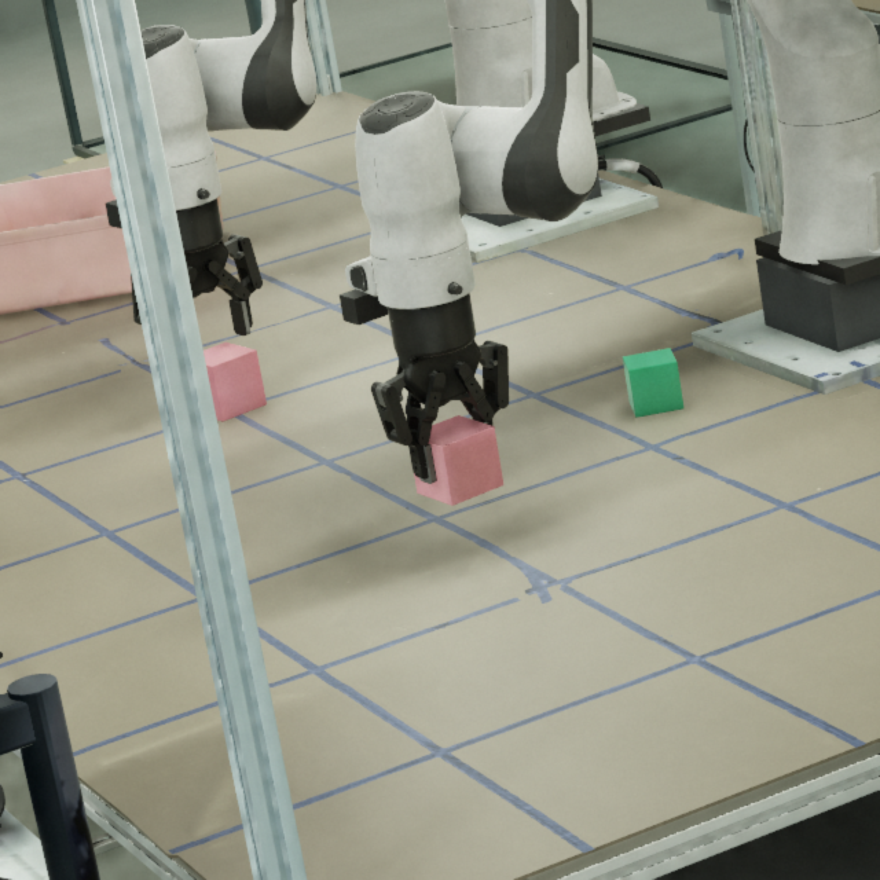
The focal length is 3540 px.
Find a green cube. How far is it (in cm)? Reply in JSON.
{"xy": [664, 393], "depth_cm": 350.4}
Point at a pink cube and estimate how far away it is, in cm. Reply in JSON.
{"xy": [465, 453], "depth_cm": 319.6}
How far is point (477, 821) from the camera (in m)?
2.691
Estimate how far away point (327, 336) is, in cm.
394.4
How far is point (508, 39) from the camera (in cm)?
415.8
